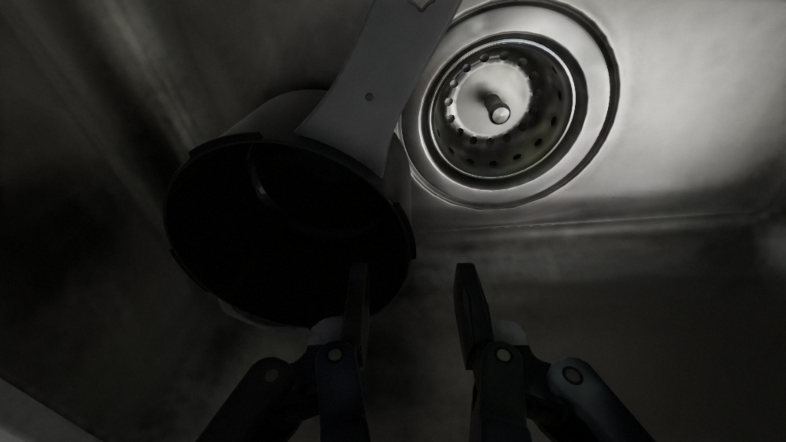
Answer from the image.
Measured left/right from the fingertips, the sink drain strainer located at <495, 99> sits 2.1 in to the right.
From where the picture was taken, the sink drain strainer located at <495, 99> is about 8.1 in away.
The pot located at <272, 263> sits 4.2 in from the gripper's fingertips.
The side-to-side move that centers the gripper on the point at <411, 125> is 0.1 in to the right.
